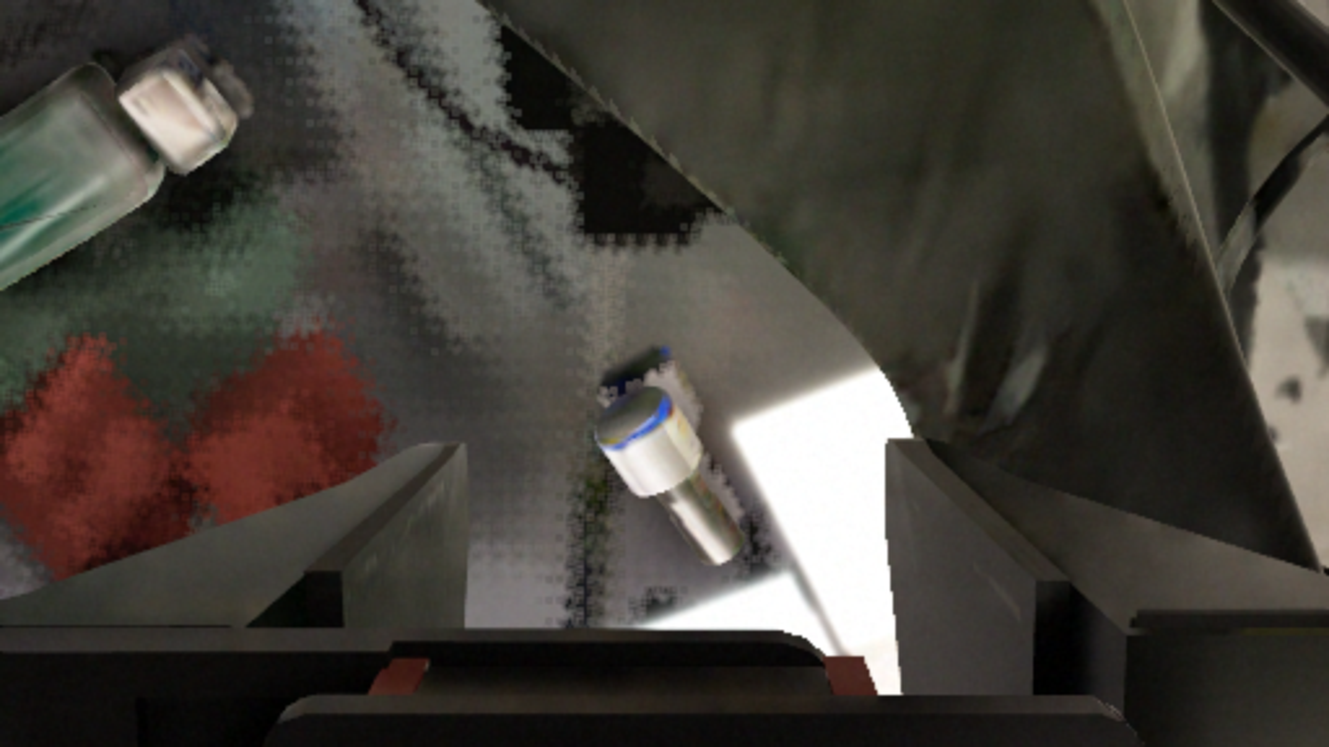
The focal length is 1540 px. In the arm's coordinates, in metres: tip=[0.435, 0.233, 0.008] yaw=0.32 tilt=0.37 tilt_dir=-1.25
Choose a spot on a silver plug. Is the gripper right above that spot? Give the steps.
Silver plug: pixel (650, 452)
Going straight down, the gripper lands at: (676, 218)
Gap right in the image ≈ -0.005 m
Gap up in the image ≈ -0.038 m
Image right, in the arm's axes = (cos(yaw), sin(yaw)) = (cos(0.32), sin(0.32)) = (0.949, 0.315)
Image up, in the arm's axes = (-sin(yaw), cos(yaw)) = (-0.315, 0.949)
Move = gap right × image right + gap up × image up = -0.005 × (0.949, 0.315) + (-0.038) × (-0.315, 0.949) = (0.007, -0.038) m
Goal = tip + move = (0.435, 0.233) + (0.007, -0.038) = (0.442, 0.195) m
Distance to move = √(0.007² + (-0.038)²) = 0.039 m
Lined up (within 0.02 m)? 0.039 ≥ 0.02, so no
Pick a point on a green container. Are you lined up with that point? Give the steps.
Green container: pixel (63, 175)
Going straight down, the gripper lands at: (676, 218)
Gap right in the image ≈ -0.102 m
Gap up in the image ≈ 0.013 m
Image right, in the arm's axes = (cos(yaw), sin(yaw)) = (cos(0.32), sin(0.32)) = (0.949, 0.315)
Image up, in the arm's axes = (-sin(yaw), cos(yaw)) = (-0.315, 0.949)
Move = gap right × image right + gap up × image up = -0.102 × (0.949, 0.315) + 0.013 × (-0.315, 0.949) = (-0.101, -0.020) m
Goal = tip + move = (0.435, 0.233) + (-0.101, -0.020) = (0.334, 0.213) m
Distance to move = √((-0.101)² + (-0.020)²) = 0.103 m
Lined up (within 0.02 m)? 0.103 ≥ 0.02, so no
